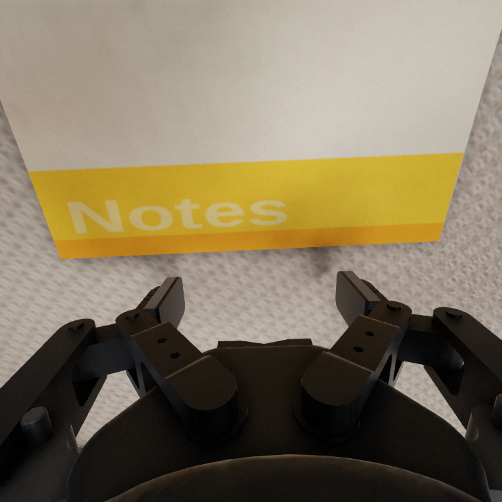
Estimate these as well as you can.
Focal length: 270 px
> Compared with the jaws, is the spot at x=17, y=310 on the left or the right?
left
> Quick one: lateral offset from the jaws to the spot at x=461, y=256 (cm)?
right 12.5
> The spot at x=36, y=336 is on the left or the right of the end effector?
left
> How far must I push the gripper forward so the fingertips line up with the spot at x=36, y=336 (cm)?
1.4
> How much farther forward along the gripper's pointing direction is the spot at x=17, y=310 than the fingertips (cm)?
1.1
